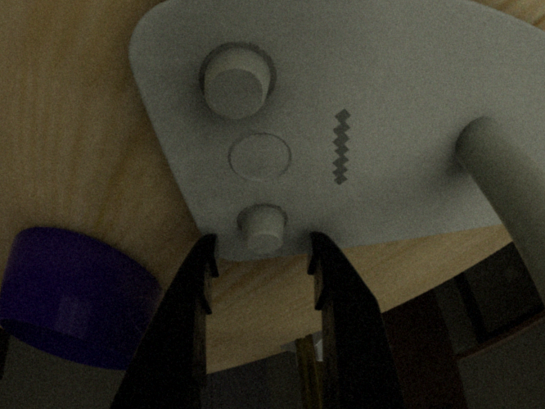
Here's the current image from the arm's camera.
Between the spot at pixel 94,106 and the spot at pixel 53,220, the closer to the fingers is the spot at pixel 94,106.
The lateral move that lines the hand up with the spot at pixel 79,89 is 46mm left.
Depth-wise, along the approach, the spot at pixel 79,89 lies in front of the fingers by 20mm.
